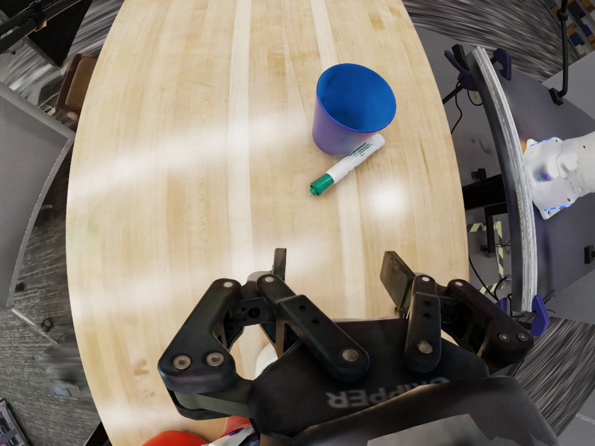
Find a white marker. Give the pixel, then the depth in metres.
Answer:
[344, 168], 0.295 metres

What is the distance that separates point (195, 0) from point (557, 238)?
949mm

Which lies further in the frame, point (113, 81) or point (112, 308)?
point (113, 81)

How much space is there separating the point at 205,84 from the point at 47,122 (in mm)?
1154

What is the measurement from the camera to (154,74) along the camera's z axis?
0.300m

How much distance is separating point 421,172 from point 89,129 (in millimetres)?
493

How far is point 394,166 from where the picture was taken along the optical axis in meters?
0.323

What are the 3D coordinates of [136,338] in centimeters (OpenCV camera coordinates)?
(-20.9, 15.0, 26.5)

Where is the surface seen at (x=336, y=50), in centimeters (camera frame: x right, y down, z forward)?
(6.0, -26.6, 33.3)

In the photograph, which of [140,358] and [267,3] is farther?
[267,3]

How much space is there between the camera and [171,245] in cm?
28.3

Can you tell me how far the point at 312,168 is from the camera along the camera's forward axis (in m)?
0.310

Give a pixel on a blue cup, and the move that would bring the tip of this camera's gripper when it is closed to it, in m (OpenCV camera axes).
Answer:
(346, 124), offset (0.039, -0.153, 0.147)

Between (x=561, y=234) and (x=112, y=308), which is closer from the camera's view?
(x=112, y=308)

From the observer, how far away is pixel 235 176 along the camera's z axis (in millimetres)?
299

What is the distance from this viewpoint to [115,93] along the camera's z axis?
29.1 cm

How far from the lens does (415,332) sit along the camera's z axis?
0.247 ft

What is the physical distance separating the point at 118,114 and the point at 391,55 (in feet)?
1.429

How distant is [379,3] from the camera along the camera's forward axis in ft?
1.182
